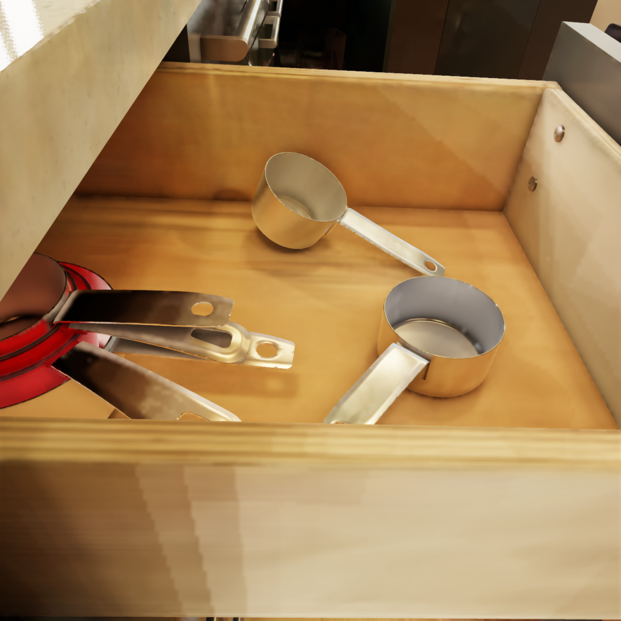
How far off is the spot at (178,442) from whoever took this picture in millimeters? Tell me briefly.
Around 117 millimetres.
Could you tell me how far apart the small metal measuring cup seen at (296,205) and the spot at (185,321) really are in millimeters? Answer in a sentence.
My estimate is 171 millimetres.
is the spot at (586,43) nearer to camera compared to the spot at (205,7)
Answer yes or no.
yes
